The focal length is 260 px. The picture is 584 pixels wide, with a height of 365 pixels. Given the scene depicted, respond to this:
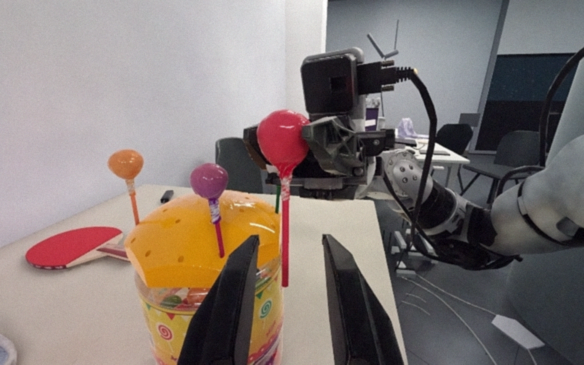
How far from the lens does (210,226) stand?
21.5cm

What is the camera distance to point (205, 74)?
4.476 feet

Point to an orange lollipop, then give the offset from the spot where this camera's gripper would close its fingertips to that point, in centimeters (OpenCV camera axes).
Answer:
[125, 170], offset (-14.5, -3.5, 10.9)

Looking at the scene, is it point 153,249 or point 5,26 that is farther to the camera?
point 5,26

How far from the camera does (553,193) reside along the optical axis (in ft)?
0.639

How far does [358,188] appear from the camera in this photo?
204mm

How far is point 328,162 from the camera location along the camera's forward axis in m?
0.129

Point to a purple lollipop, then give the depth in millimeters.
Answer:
(213, 183), 175 millimeters

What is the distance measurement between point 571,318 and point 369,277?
133.4 centimetres

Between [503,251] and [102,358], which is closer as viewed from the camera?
[503,251]

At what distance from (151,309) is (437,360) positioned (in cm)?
138.4

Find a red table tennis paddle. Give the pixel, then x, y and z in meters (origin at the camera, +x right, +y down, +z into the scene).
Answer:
[93, 239], at (-0.439, 0.127, 0.567)

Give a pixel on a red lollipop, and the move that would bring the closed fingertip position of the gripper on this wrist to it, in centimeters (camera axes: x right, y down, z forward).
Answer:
(281, 134), offset (-0.4, -4.7, 0.3)

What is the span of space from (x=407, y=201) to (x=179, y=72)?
1181 mm

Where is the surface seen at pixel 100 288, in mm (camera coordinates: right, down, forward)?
(-333, 184, 444)

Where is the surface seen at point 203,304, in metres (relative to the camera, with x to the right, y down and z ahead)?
(-0.028, 0.039, 0.081)

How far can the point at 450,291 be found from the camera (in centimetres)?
154.1

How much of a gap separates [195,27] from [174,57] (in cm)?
25.2

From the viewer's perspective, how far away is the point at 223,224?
218 mm

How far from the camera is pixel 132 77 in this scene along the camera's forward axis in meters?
0.899

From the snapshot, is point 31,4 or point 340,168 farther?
point 31,4
